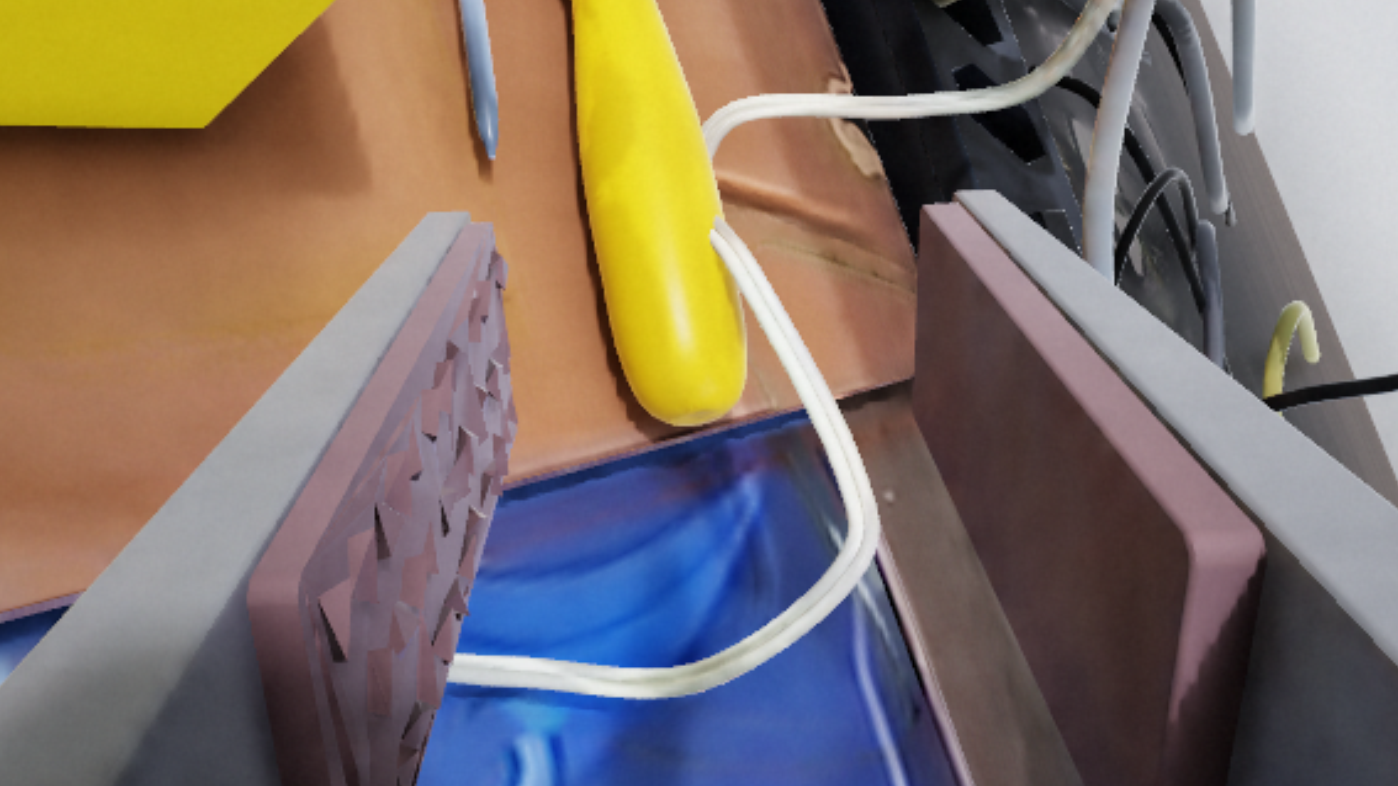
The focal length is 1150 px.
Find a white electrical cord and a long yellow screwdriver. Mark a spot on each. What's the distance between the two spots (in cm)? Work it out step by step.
White electrical cord: at (622, 683), depth ~ 17.1 cm
Long yellow screwdriver: at (632, 215), depth ~ 18.4 cm
Gap in the image plane ~ 7.1 cm
Depth gap = 18.4 - 17.1 = 1.3 cm
Total distance = sqrt(gap in the image plane**2 + depth gap**2) = sqrt(7.1**2 + 1.3**2) = 7.2 cm
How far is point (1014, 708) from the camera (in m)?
0.26
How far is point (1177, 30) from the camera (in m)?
0.32
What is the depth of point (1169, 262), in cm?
39.4
